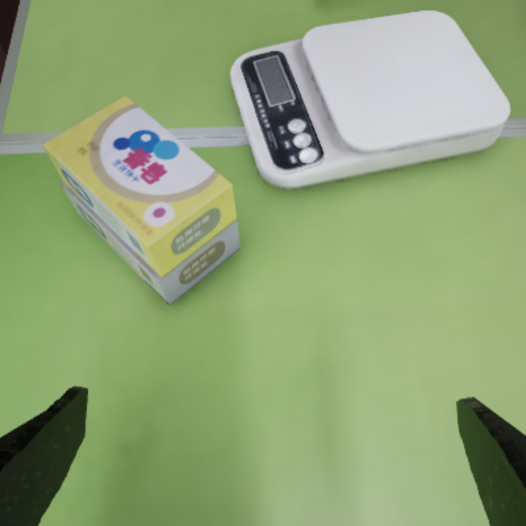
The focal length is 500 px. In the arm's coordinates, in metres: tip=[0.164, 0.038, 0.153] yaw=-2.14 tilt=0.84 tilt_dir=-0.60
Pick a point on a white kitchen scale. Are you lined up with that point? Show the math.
White kitchen scale: pixel (316, 124)
Going straight down, the gripper lands at: (278, 472)
Gap right in the image: about 0.022 m
Gap up in the image: about 0.237 m
Image right, in the arm's axes = (cos(yaw), sin(yaw)) = (cos(-2.14), sin(-2.14)) = (-0.539, -0.842)
Image up, in the arm's axes = (-sin(yaw), cos(yaw)) = (0.842, -0.539)
Move = gap right * image right + gap up * image up = 0.022 * (-0.539, -0.842) + 0.237 * (0.842, -0.539) = (0.188, -0.146) m
New position = tip + move = (0.164, 0.038) + (0.188, -0.146) = (0.352, -0.108) m
Length of the move = sqrt(0.188^2 + (-0.146)^2) = 0.238 m
Lined up (within 0.02 m)? 0.238 >= 0.02, so no
